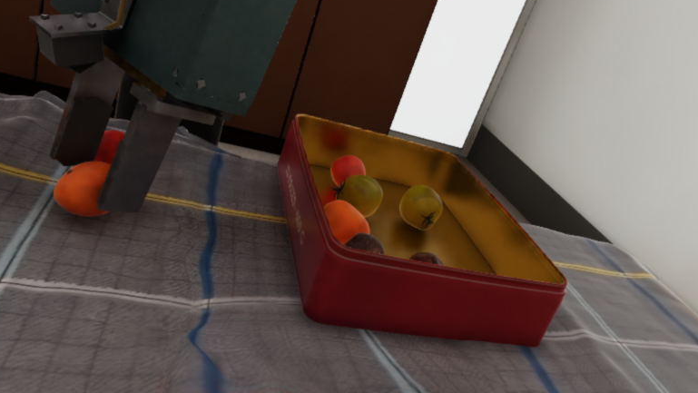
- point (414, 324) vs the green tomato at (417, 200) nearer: point (414, 324)
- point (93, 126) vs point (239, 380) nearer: point (239, 380)
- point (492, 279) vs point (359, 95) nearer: point (492, 279)
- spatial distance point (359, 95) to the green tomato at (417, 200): 1.706 metres
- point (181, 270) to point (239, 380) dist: 0.093 metres
